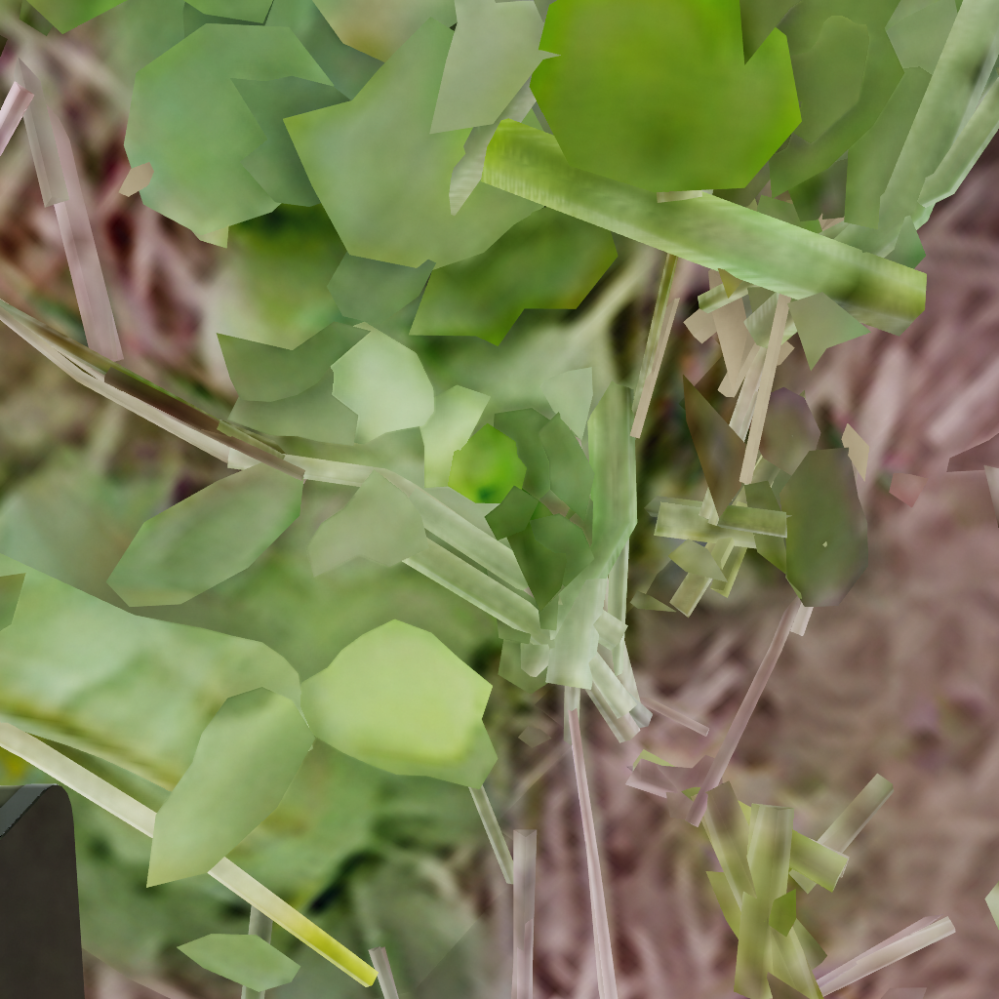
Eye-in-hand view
### The gripper must shift which way to line up with point (111, 820), left or right?
Left.

### Please say distance from gripper finger tip until point (894, 1). Measure in cm.
10.4 cm.

### left or right of the gripper, point (401, 31)?
Left.

### If the end effector travels 20 cm straight along where it's pointed, does it stop short of point (401, 31)? Write 1 for yes and 0 for no.
0

### Does the TCP fall short of point (111, 820) after 18 cm along its heading? Write 1 for yes and 0 for no.
0

### In the gripper's own coordinates, how far up or down is point (401, 31) from its approach axis in cm?
8.0 cm up.

